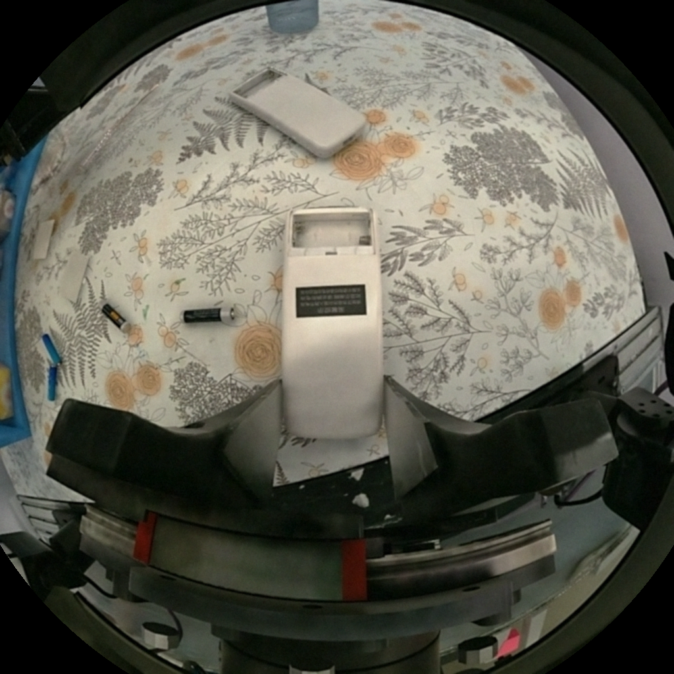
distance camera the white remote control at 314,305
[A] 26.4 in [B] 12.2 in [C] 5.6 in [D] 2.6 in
C
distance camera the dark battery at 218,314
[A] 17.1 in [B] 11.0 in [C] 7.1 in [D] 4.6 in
C
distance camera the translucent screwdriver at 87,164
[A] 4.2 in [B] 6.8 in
B
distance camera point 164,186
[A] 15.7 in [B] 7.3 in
B
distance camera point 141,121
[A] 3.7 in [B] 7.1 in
B
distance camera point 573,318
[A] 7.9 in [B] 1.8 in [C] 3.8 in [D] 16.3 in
A
